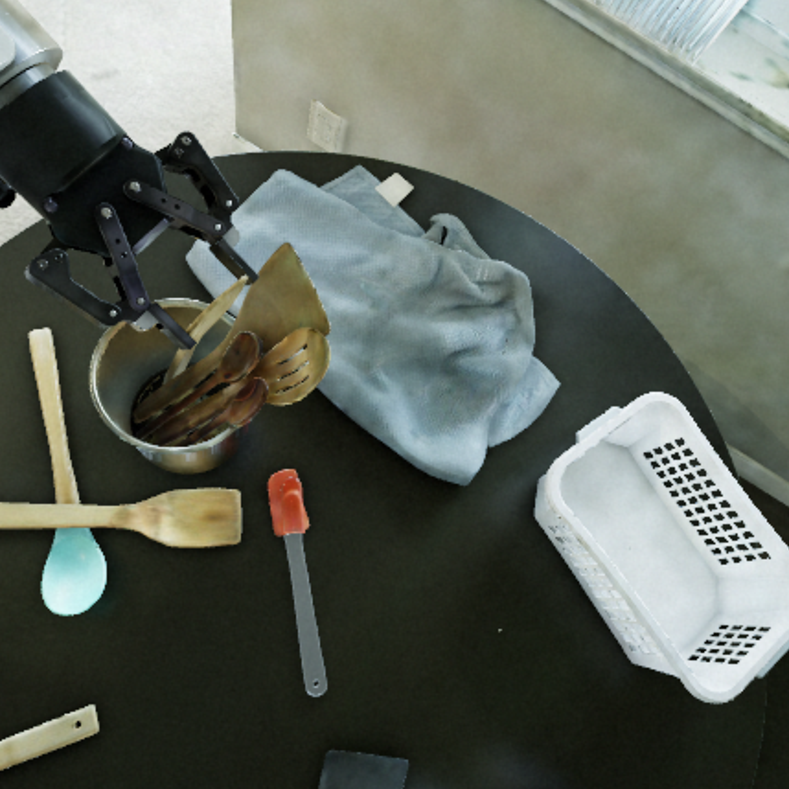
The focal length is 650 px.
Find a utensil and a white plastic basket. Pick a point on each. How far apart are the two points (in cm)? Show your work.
Utensil: pixel (291, 514), depth: about 70.8 cm
White plastic basket: pixel (672, 618), depth: about 77.6 cm
Gap in the image plane: about 46.3 cm
Depth gap = 77.6 - 70.8 = 6.8 cm
Distance = sqrt(gap in the image plane^2 + depth gap^2) = sqrt(46.3^2 + 6.8^2) = 46.8 cm
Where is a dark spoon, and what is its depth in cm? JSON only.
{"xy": [245, 412], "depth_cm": 56.6}
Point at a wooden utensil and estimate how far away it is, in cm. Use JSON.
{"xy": [227, 295], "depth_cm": 44.8}
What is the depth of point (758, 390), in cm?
142.5
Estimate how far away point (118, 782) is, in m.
0.612
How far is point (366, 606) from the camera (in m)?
0.708
